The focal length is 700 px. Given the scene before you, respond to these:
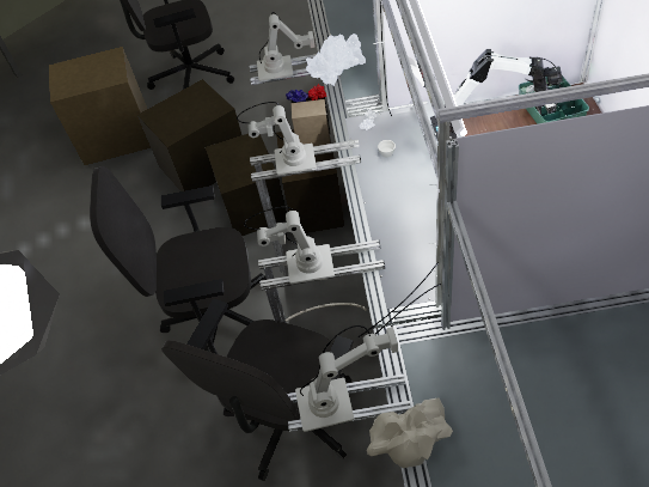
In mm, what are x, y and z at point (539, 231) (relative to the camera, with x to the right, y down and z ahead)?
(737, -41, 2409)

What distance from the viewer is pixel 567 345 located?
2.681 meters

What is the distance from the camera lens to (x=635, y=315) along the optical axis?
8.942 feet

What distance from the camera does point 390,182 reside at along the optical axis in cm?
328.9

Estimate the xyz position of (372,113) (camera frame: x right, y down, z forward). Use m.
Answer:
(0.242, -0.660, 3.551)

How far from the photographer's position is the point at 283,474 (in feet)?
10.753

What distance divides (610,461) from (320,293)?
1833 mm

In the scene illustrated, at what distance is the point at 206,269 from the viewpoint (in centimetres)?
343.9

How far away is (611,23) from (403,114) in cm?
104.9

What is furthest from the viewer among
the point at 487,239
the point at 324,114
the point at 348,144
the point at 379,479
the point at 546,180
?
the point at 324,114

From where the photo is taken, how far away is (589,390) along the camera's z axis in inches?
100.78

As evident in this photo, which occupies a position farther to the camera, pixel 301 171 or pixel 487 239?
pixel 301 171

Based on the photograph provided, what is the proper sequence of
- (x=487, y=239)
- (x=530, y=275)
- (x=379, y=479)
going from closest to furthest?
(x=487, y=239) → (x=530, y=275) → (x=379, y=479)

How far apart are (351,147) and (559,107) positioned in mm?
1038

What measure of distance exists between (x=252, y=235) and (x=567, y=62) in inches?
77.75

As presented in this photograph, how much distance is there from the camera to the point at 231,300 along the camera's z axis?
10.859 ft

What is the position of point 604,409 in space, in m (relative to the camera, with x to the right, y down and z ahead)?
(0.994, 0.590, 2.510)

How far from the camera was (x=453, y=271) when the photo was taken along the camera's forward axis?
2527 mm

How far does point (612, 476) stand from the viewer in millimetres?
2367

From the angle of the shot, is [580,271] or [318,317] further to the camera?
[318,317]

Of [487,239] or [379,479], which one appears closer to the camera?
[487,239]

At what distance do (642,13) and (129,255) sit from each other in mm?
2412

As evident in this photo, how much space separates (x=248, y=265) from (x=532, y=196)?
158.6cm
